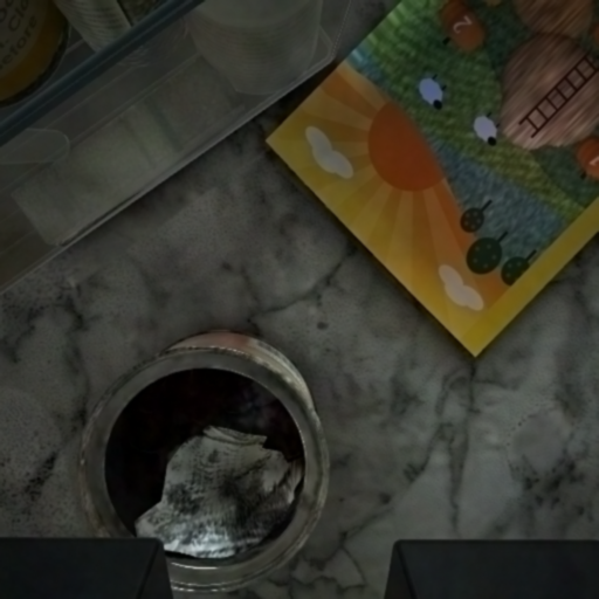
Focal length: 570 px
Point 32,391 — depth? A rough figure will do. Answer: 25 cm.
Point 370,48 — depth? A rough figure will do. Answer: 23 cm.
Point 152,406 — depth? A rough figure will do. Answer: 23 cm.
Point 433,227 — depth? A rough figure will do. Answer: 25 cm.
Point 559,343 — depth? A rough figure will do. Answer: 26 cm.
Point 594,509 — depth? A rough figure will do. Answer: 26 cm.
